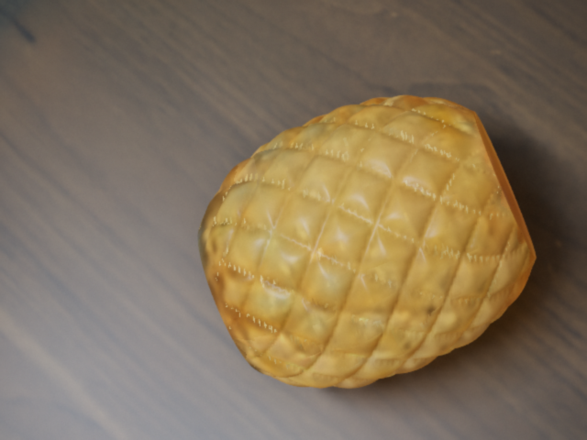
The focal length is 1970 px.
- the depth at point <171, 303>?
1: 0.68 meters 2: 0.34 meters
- 1
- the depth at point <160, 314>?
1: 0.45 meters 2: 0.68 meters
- 2
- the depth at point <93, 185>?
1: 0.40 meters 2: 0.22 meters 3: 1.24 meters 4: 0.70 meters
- 4
